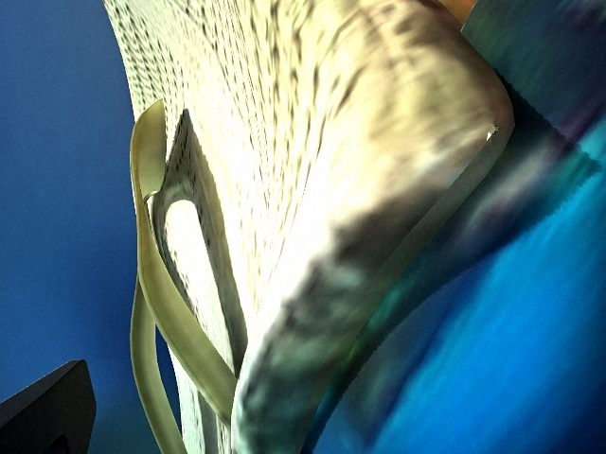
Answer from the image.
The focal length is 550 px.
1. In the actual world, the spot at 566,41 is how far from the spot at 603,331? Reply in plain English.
I get 28 millimetres.
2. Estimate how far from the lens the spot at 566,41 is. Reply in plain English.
Roughly 55 millimetres from the viewpoint.
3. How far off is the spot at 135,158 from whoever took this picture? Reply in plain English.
Approximately 227 millimetres.
